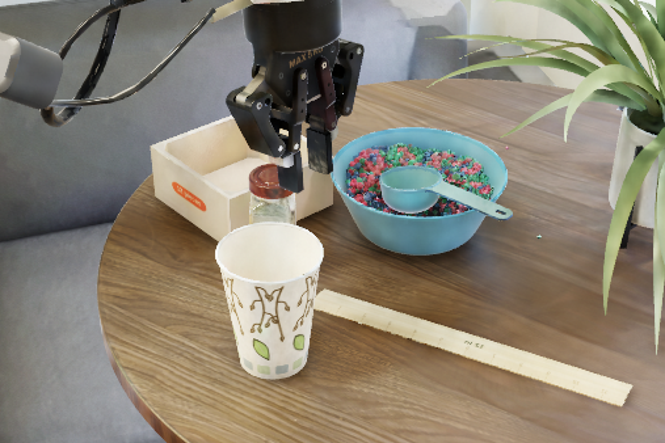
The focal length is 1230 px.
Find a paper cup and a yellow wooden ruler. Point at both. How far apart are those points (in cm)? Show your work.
Paper cup: pixel (286, 290), depth ≈ 98.1 cm
Yellow wooden ruler: pixel (487, 350), depth ≈ 108.7 cm
Gap in the image plane ≈ 17.4 cm
Depth gap = 108.7 − 98.1 = 10.6 cm
Straight-line distance = √(gap in the image plane² + depth gap²) = √(17.4² + 10.6²) = 20.4 cm
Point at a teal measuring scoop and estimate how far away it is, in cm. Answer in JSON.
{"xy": [400, 192], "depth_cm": 117.2}
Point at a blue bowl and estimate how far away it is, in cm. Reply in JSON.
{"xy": [402, 239], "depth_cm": 117.3}
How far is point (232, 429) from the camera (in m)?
1.00
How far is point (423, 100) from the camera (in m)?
1.47
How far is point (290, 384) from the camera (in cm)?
104.6
